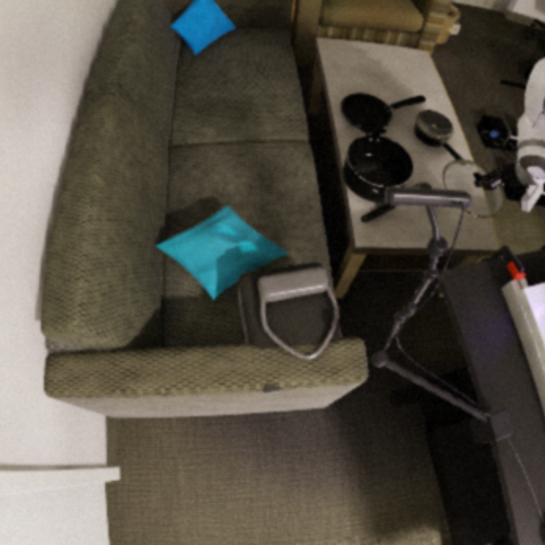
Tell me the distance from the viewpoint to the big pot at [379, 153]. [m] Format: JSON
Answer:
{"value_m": 1.42}
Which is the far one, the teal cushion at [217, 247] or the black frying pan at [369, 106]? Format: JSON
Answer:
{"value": "black frying pan"}
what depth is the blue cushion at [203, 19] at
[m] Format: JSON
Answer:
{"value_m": 1.61}
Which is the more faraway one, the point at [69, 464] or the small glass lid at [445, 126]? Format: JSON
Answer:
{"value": "small glass lid at [445, 126]"}
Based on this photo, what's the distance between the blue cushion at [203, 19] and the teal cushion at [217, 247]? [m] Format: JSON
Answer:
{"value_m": 1.16}
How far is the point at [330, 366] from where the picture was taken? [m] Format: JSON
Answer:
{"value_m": 0.96}
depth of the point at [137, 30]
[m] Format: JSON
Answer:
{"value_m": 1.30}
